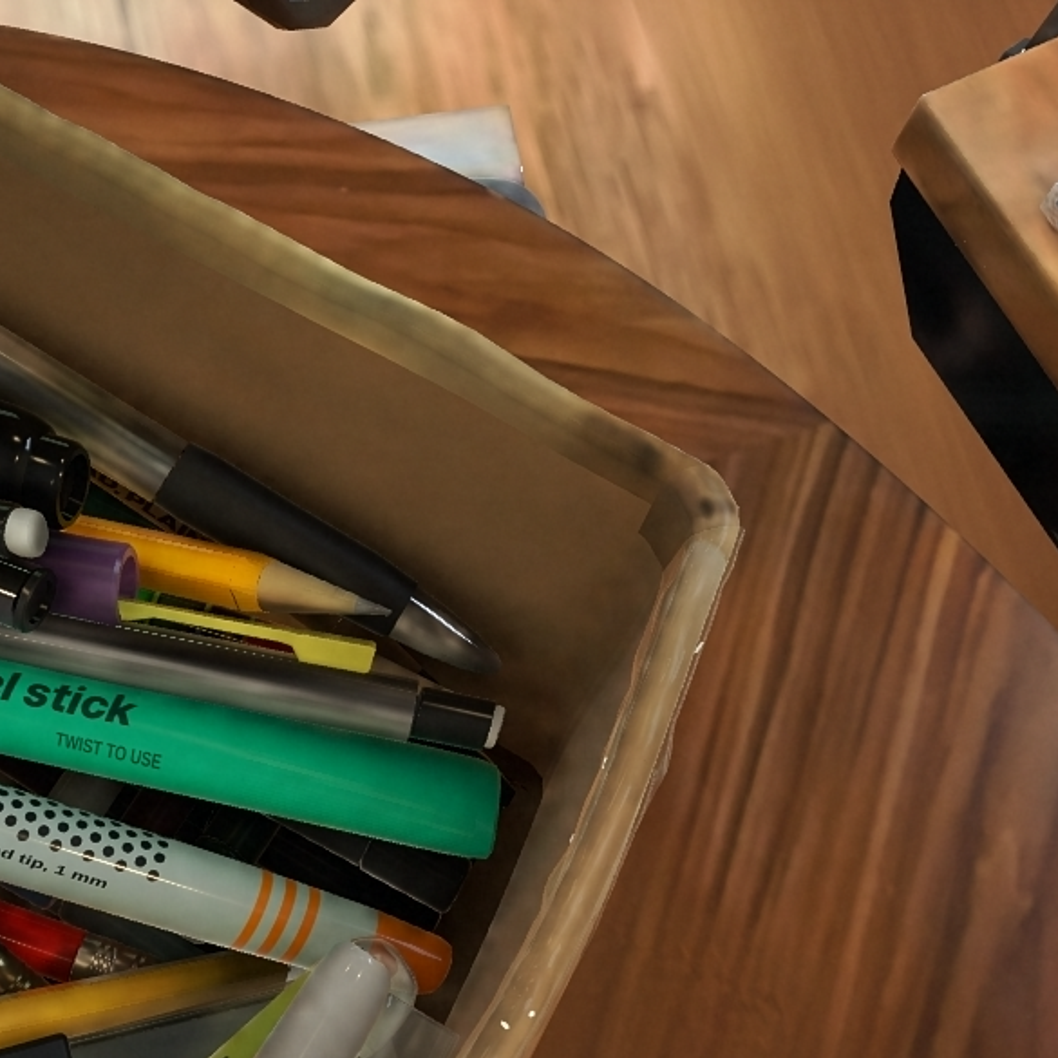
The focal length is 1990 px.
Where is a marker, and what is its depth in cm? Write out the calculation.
Pixel: (141, 878)
Opposite edges: (122, 916), (148, 832)
Apparent size = √((148 − 122)² + (916 − 832)²) = 88 px
Real size ≈ 1.2 cm
Depth = focal length × real size / apparent size = 1990 × 1.2 / 88 = 27.1 cm
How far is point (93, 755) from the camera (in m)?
0.261
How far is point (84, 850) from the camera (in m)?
0.262
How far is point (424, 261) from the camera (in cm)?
36.3
